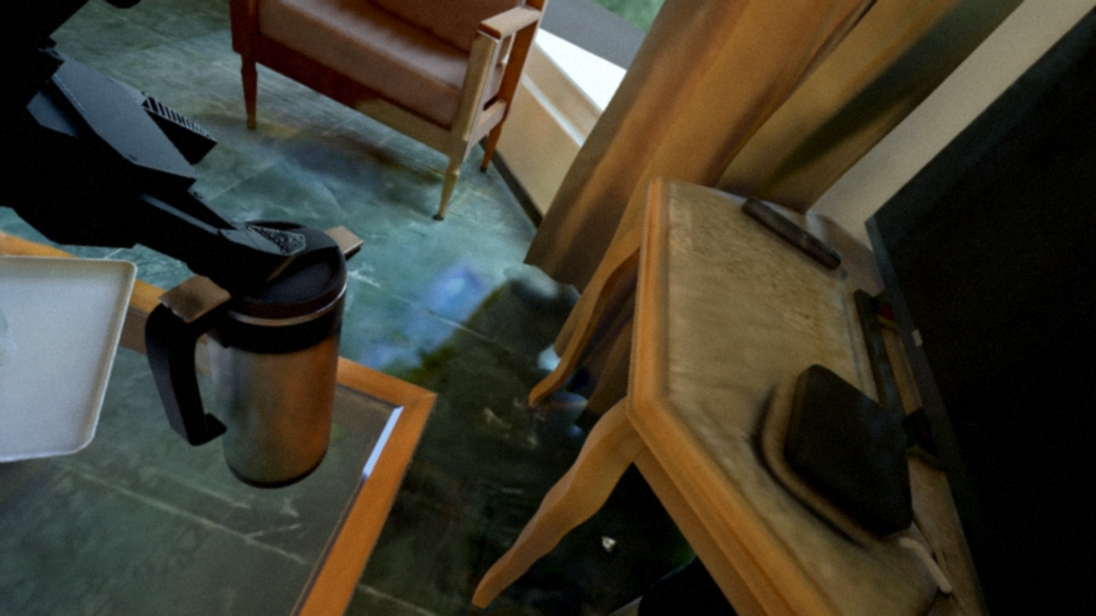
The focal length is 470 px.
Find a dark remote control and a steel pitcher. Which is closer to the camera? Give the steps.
Dark remote control: pixel (773, 220), depth ≈ 76.2 cm
Steel pitcher: pixel (287, 382), depth ≈ 40.0 cm
Comparison: 40.0 < 76.2
Closer: steel pitcher
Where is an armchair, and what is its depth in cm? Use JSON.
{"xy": [393, 71], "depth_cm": 132.5}
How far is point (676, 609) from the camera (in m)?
0.671
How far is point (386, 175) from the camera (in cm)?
165.3
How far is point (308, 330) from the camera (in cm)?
36.9
